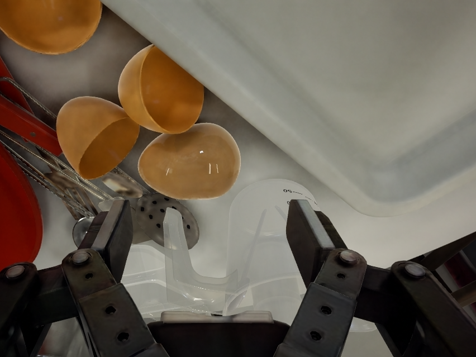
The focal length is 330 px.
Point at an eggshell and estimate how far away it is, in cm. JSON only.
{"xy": [98, 126], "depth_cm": 16.6}
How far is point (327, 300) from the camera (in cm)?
8.7
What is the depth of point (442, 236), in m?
0.281
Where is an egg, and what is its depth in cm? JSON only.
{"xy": [191, 171], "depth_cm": 17.8}
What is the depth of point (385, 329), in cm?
10.8
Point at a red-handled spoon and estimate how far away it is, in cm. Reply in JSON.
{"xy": [48, 140], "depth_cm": 19.6}
